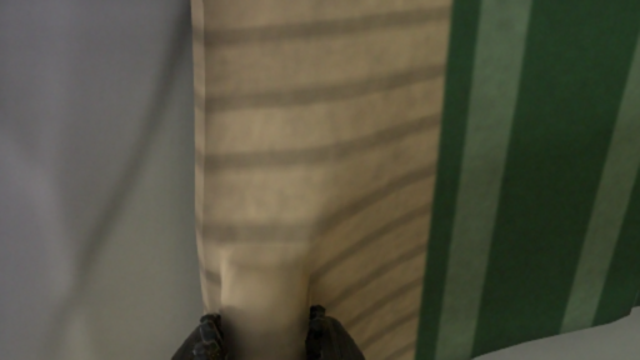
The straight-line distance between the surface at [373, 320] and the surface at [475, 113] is three centimetres.
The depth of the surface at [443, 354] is thirteen centimetres.
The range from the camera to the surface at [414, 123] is ten centimetres.
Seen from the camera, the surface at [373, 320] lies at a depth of eleven centimetres.
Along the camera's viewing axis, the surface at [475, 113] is ten centimetres out.
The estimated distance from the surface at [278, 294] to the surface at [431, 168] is three centimetres.
